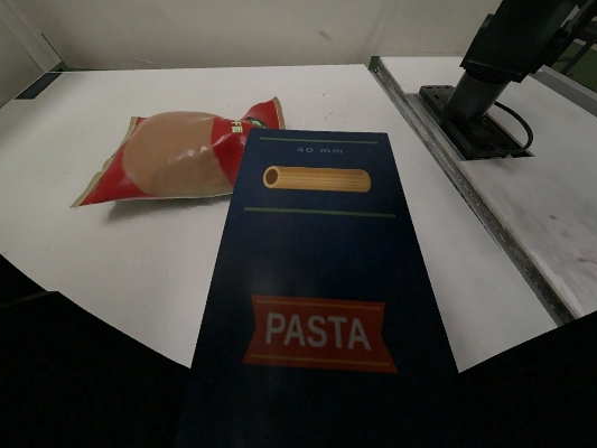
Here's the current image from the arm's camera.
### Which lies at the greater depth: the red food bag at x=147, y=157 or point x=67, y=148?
point x=67, y=148

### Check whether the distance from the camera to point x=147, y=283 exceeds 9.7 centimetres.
yep

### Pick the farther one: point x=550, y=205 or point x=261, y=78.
point x=261, y=78

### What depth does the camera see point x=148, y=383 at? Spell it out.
five centimetres

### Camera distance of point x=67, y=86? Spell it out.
forty-two centimetres

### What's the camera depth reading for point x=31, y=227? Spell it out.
twenty-four centimetres

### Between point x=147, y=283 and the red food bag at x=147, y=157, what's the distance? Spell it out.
thirteen centimetres

